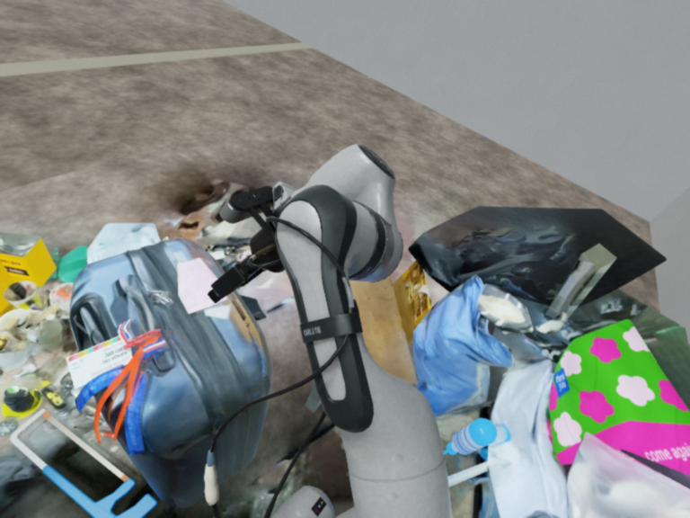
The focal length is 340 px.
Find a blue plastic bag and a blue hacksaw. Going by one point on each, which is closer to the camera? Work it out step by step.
Blue plastic bag: at (451, 378), depth ≈ 108.0 cm
Blue hacksaw: at (103, 506), depth ≈ 87.8 cm
Depths: 87.8 < 108.0
Closer to the camera: blue hacksaw
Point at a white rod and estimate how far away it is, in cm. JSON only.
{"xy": [483, 467], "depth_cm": 98.0}
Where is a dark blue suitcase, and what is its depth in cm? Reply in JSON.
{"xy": [199, 389], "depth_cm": 55.1}
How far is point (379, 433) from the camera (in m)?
0.334
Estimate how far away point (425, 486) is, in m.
0.335
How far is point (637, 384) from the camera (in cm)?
86.7
